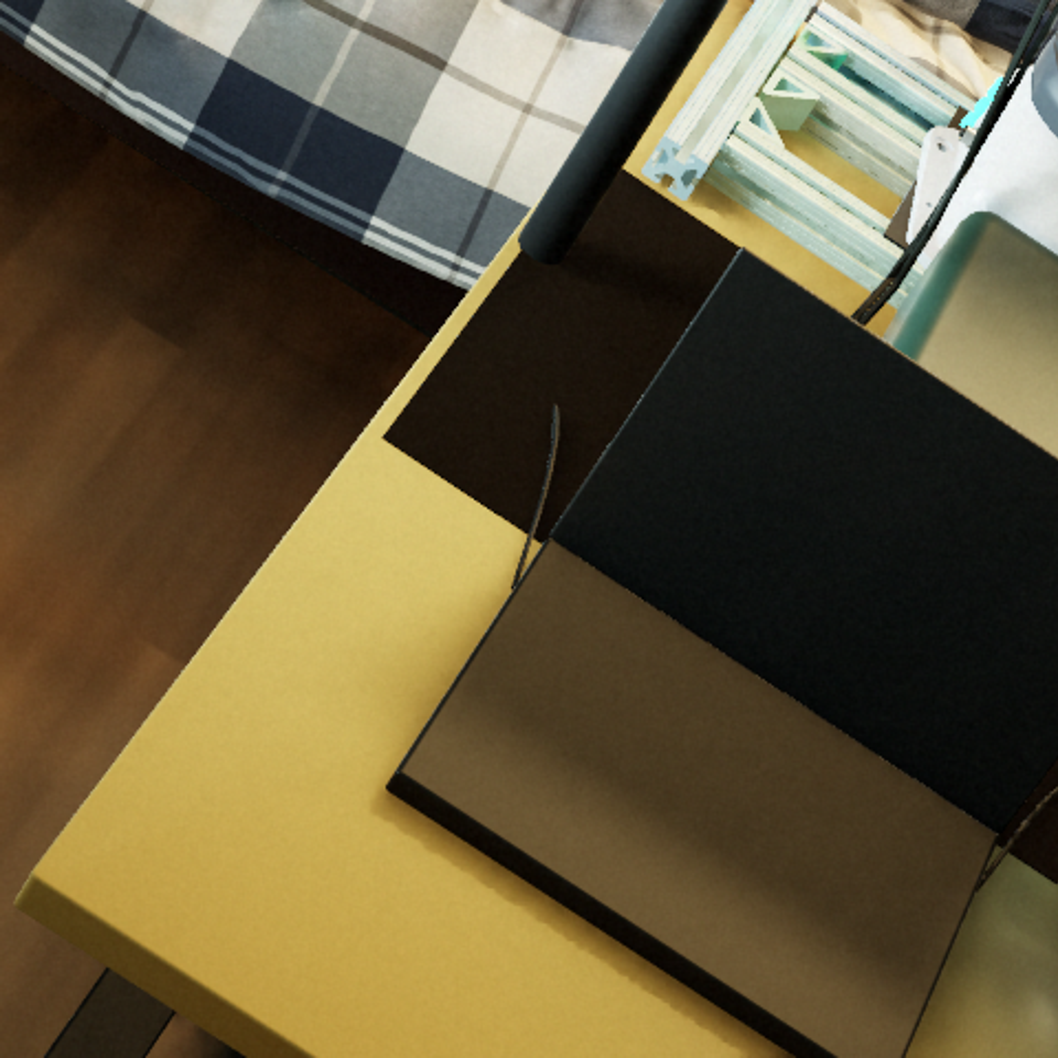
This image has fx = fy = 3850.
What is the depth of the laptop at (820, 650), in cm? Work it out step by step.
Real size: about 39.3 cm
Opposite edges: (627, 947), (981, 405)
Size in pixels = sqrt((981 - 627)^2 + (947 - 405)^2) = 647 px
Distance from the camera = focal length * real size / size in pixels = 3850 * 39.3 / 647 = 233.9 cm
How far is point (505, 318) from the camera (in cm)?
253.8
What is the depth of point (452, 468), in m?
2.415
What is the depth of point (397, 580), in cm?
232.5
